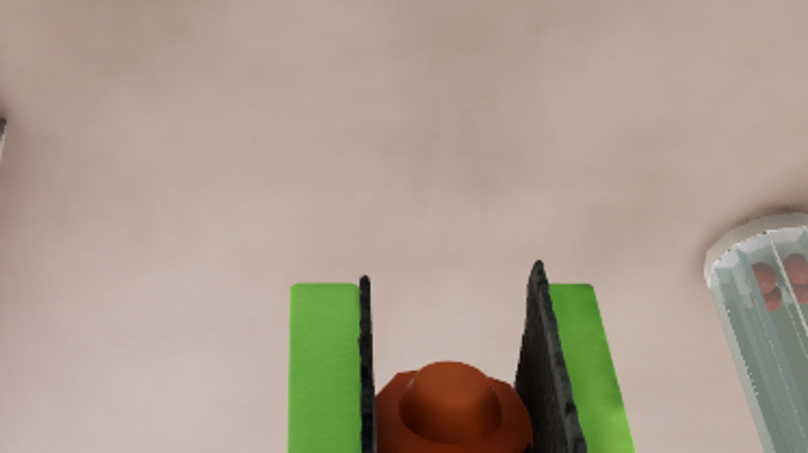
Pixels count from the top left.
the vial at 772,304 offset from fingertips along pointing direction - 4.9 centimeters
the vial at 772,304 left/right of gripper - Right
